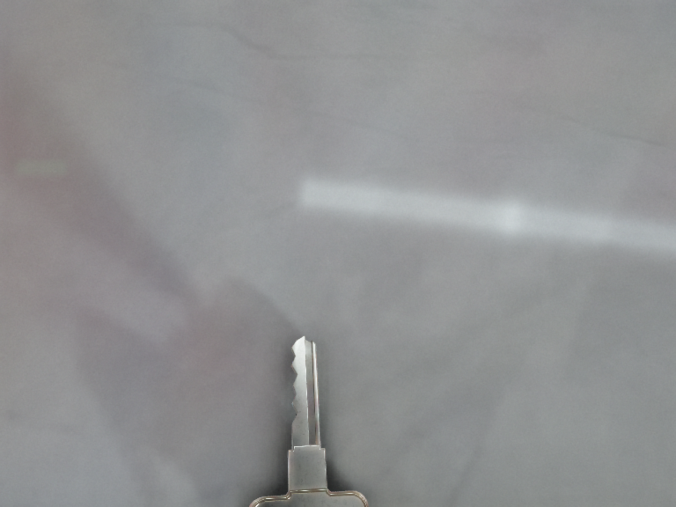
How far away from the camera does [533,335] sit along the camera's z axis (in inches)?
4.37

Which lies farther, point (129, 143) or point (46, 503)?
point (129, 143)

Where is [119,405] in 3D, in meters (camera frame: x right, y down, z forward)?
(-0.048, 0.033, 0.110)

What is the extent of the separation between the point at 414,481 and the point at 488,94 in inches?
3.86

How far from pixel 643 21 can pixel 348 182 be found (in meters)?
0.097

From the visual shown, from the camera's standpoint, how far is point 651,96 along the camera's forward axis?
13.3 cm

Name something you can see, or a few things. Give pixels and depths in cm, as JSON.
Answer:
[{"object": "key", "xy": [313, 468], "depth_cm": 9.9}]

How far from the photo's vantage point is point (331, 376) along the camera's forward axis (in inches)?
4.34

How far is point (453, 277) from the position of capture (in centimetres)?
11.7

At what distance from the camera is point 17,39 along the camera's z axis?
15.4 cm

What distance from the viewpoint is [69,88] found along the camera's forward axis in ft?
0.476

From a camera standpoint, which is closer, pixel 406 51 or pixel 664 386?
pixel 664 386

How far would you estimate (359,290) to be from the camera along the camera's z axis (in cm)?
11.7

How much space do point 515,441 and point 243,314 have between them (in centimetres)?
6.4

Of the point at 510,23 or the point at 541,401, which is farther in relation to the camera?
the point at 510,23

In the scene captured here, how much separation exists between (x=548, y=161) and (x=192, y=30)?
0.355 ft

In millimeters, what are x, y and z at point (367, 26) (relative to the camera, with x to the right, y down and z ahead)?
(9, -66, 147)

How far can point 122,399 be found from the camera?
4.36 inches
